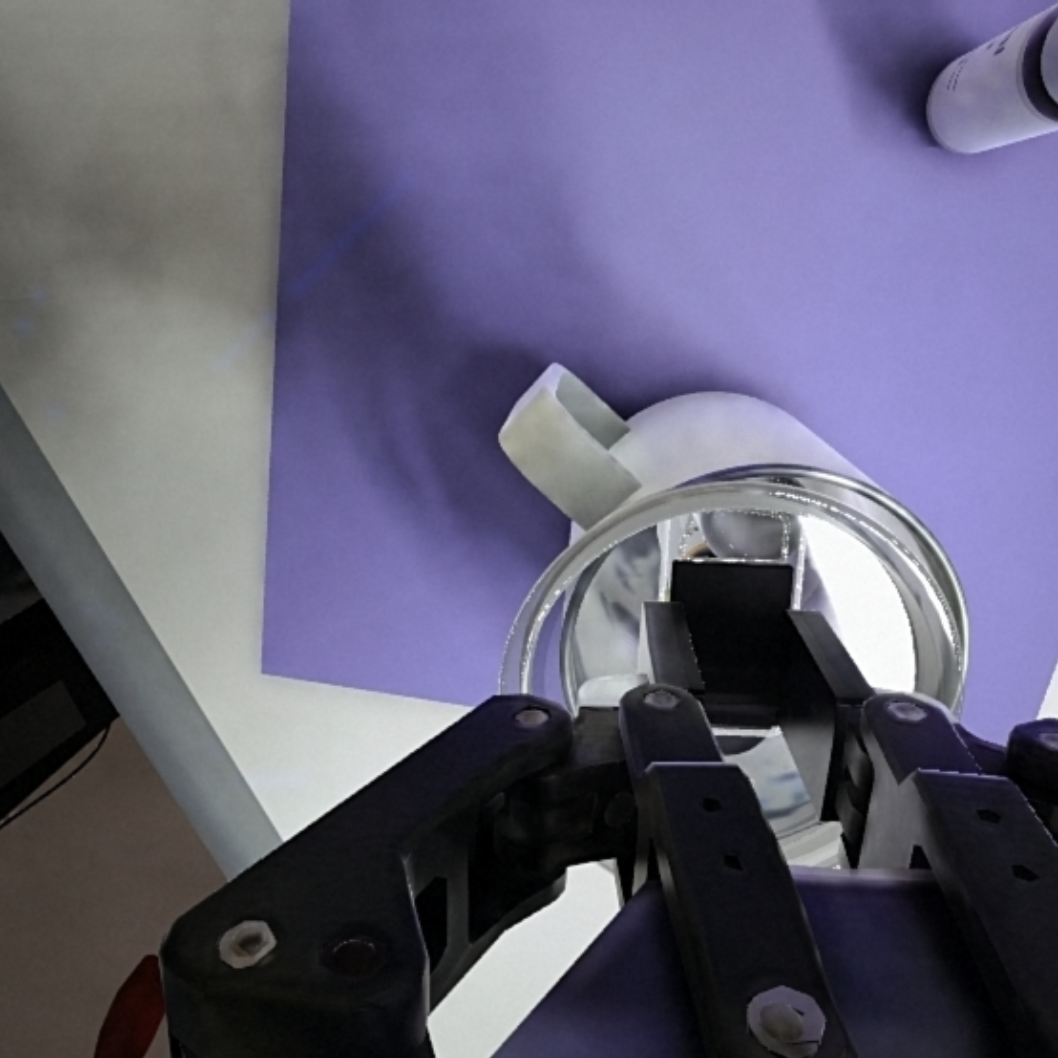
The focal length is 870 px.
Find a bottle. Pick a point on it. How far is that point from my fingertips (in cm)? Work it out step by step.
Where the fingertips would meet: pixel (725, 654), depth ≈ 16.8 cm
Bottle: pixel (1022, 107), depth ≈ 18.7 cm
Forward = object depth - fingertip depth = 18.7 - 16.8 = 1.9 cm
Right of the fingertips ≈ 6.7 cm
Down from the fingertips ≈ -11.5 cm
Total distance = sqrt(forward^2 + right^2 + down^2) = sqrt(1.9^2 + 6.7^2 + (-11.5)^2) = 13.4 cm
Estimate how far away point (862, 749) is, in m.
0.12
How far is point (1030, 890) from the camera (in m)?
0.08
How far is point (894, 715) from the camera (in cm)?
12.1
